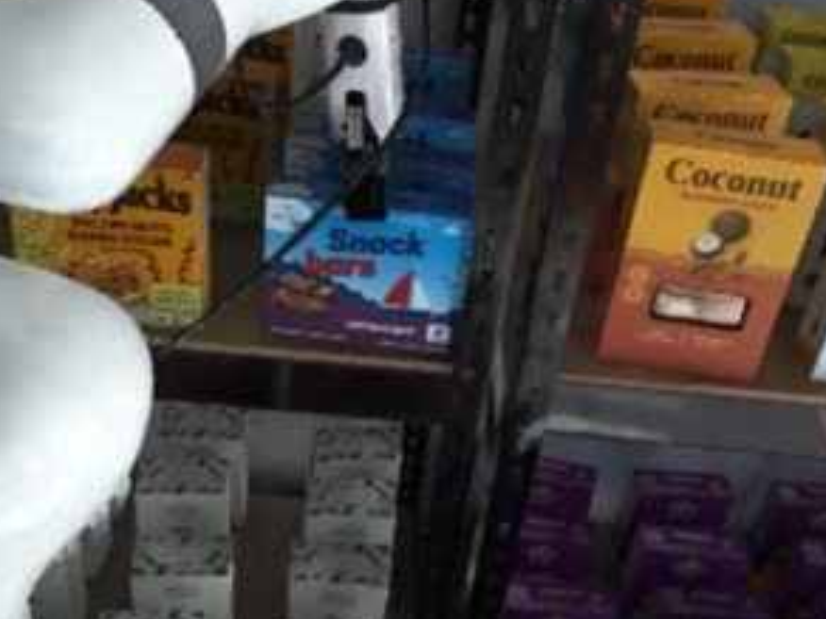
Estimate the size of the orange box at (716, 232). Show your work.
Physical size ≈ 21.1 cm
Endpoints: (682, 369), (742, 130)
Size in the image = sqrt((742 - 682)^2 + (369 - 130)^2) = 246 px
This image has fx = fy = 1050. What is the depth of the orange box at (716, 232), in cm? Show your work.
Distance from the camera = focal length * physical size / size in the image = 1050 * 21.1 / 246 = 90.1 cm
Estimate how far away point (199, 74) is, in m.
0.487
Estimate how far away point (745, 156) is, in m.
0.783
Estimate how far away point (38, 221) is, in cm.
83.2
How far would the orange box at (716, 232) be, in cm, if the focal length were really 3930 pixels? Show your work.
Distance from the camera = focal length * physical size / size in the image = 3930 * 21.1 / 246 = 337.1 cm
